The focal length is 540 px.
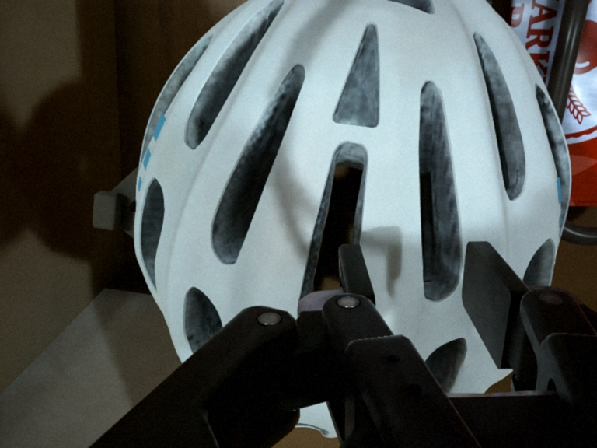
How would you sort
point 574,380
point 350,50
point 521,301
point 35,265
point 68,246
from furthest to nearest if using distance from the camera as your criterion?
1. point 68,246
2. point 35,265
3. point 350,50
4. point 521,301
5. point 574,380

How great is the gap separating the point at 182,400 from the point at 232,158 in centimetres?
12.5

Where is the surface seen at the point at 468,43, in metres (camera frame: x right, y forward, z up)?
(0.062, 0.197, 0.066)

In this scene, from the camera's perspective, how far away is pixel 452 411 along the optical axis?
7.9 centimetres

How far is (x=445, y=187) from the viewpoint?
0.20 meters

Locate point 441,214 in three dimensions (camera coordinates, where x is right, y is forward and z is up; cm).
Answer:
(5.4, 20.3, 0.4)

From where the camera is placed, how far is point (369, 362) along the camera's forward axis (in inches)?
3.61

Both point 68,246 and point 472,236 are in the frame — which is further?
point 68,246

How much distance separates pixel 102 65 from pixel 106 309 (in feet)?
1.47

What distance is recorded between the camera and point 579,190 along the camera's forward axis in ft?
1.57

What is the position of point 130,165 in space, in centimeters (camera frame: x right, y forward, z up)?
(-33.9, 109.1, 11.9)

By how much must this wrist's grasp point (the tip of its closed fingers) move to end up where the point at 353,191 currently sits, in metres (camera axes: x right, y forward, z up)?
(-0.003, 0.146, 0.034)

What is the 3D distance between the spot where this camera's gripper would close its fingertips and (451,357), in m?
0.07

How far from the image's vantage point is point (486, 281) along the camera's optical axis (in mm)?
147

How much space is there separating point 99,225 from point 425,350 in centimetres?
21.3

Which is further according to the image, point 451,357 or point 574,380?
point 451,357

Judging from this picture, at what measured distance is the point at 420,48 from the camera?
19.2 cm

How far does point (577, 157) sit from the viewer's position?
468 mm

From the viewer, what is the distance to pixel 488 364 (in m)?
0.22

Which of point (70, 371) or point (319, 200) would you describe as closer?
point (319, 200)

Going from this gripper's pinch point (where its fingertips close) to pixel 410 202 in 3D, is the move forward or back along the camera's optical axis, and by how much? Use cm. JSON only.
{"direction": "forward", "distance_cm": 2.8}

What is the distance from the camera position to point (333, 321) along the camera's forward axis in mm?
114

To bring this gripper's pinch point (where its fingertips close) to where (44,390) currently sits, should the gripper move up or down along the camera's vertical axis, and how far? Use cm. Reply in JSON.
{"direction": "down", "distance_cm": 23.4}

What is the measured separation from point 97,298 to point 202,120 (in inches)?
36.27

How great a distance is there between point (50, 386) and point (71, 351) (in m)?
0.09

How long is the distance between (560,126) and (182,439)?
8.38 inches

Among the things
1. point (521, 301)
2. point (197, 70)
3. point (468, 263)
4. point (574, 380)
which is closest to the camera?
point (574, 380)
